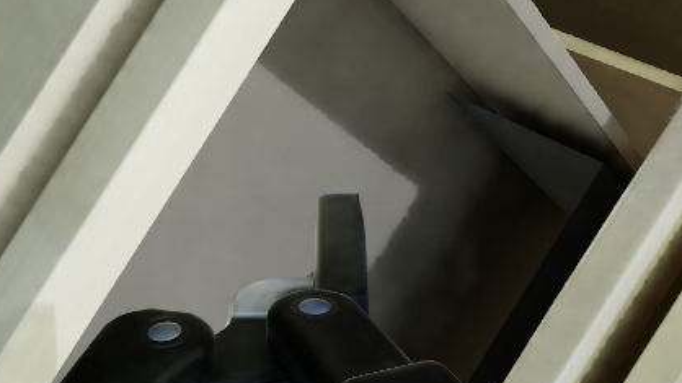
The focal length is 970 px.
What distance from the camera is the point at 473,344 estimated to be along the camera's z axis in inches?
25.17

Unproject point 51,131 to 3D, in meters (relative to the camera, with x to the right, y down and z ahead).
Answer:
(-0.077, -0.016, 0.258)

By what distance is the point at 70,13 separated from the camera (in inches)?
10.20

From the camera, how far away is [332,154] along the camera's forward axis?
0.458 m

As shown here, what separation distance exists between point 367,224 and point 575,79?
143 mm

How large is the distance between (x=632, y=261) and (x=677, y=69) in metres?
0.324

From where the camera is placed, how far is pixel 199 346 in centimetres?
11.2

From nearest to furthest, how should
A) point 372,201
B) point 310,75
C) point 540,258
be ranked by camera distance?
point 310,75 → point 372,201 → point 540,258

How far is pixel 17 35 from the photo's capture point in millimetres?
269

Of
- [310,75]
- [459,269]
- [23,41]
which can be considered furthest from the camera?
[459,269]

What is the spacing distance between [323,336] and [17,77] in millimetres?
178

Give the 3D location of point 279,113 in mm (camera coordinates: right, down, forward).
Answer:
(-27, -34, 422)

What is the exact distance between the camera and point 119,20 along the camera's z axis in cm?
25.9

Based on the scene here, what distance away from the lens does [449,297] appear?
59.1 centimetres

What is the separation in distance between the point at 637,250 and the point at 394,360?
30.7cm

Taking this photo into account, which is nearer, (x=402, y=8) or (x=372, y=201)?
(x=402, y=8)

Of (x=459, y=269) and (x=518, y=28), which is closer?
(x=518, y=28)

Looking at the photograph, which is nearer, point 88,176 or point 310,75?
point 88,176

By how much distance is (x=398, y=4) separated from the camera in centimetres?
43.9

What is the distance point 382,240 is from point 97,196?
30.0 cm

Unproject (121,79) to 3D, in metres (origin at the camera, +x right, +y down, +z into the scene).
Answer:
(-0.054, -0.028, 0.239)

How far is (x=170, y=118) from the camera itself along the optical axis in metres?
0.231

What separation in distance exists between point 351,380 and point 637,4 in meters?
0.561
